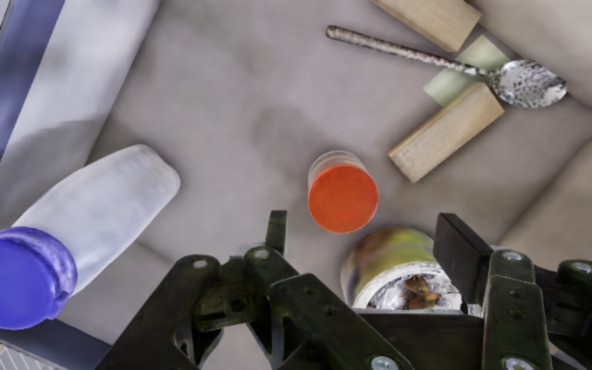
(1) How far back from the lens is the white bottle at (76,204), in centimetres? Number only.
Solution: 16.6
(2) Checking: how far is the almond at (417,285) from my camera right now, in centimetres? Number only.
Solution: 25.0
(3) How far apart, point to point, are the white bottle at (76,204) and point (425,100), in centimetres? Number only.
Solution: 22.0
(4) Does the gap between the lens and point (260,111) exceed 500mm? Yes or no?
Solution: No.
